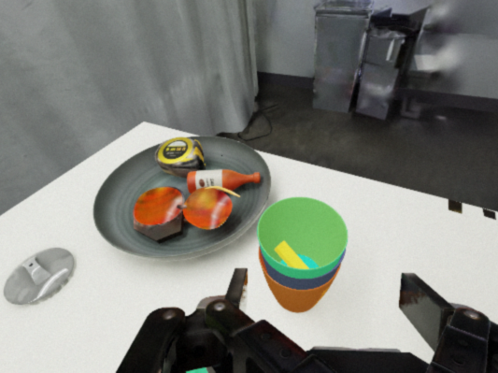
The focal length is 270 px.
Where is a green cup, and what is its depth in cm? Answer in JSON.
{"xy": [305, 217], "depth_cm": 27.5}
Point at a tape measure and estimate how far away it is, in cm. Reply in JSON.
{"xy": [179, 160], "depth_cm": 42.3}
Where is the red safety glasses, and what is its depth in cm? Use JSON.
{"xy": [213, 209], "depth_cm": 35.6}
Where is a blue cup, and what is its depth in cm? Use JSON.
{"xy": [320, 281], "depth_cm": 22.9}
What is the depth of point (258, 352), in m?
0.080
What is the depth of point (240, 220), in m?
0.380
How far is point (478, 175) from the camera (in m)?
1.566
